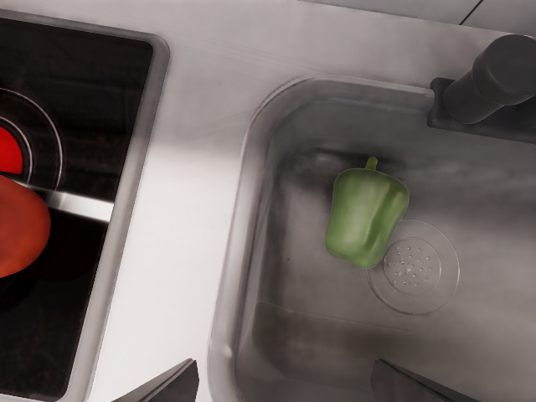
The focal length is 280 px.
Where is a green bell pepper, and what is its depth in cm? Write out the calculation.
Pixel: (379, 197)
Endpoints: (339, 258), (381, 172)
Span in the image = √((381 − 339)² + (258 − 172)²) = 96 px
True span ≈ 5.5 cm
Depth = focal length × true span ÷ span in the image = 280 × 5.5 ÷ 96 = 16.0 cm
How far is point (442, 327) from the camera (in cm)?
18.9
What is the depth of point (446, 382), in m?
0.182
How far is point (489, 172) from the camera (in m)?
0.198
